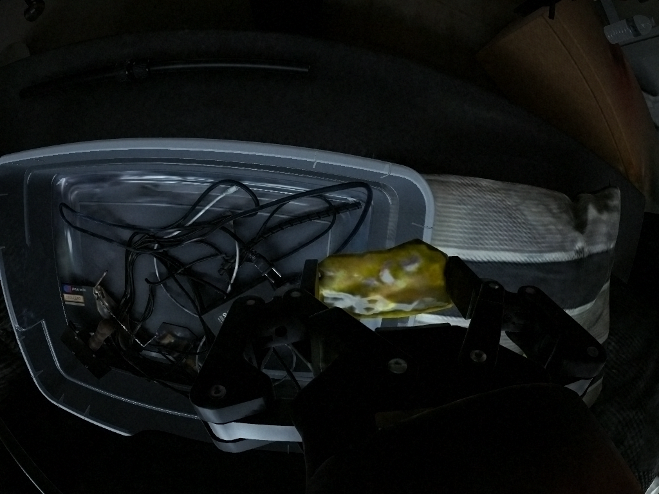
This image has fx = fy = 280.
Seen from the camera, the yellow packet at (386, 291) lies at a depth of 15.6 centimetres.
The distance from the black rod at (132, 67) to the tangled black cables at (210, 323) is 38.0 centimetres.
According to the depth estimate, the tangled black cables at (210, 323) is 35.6 centimetres from the camera.
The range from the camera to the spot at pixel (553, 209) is 27.0 centimetres.
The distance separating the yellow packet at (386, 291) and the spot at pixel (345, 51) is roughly 34.2 centimetres.
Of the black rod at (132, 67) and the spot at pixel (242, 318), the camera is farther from the black rod at (132, 67).
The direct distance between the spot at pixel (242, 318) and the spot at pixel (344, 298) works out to 7.4 centimetres.
